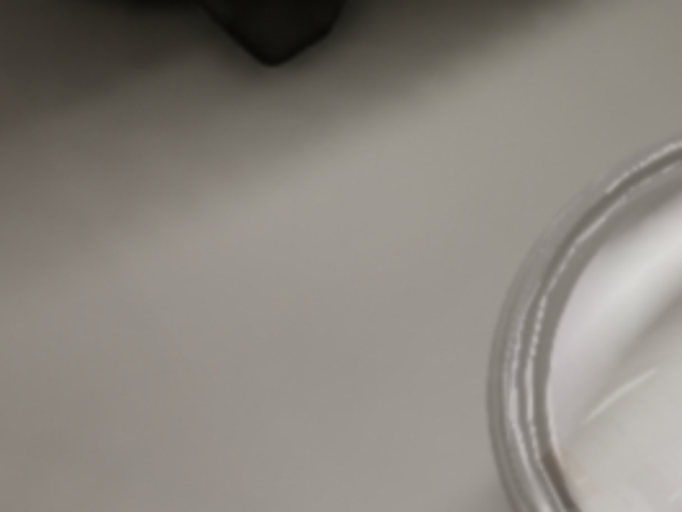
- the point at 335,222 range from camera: 56.9 cm
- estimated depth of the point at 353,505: 53.7 cm
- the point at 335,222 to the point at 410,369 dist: 4.1 cm
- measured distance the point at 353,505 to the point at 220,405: 3.8 cm
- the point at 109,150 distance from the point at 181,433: 7.4 cm
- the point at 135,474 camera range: 54.1 cm
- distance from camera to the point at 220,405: 54.8 cm
